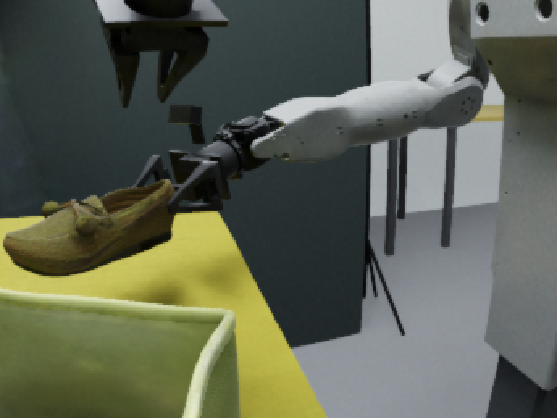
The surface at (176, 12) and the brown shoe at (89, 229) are 273 mm apart.
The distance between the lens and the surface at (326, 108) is 801 mm.
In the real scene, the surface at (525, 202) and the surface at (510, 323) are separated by 184 mm, point to point.
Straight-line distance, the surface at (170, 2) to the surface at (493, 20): 425 mm.
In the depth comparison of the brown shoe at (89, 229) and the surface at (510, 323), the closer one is the brown shoe at (89, 229).
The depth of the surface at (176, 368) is 324 mm.
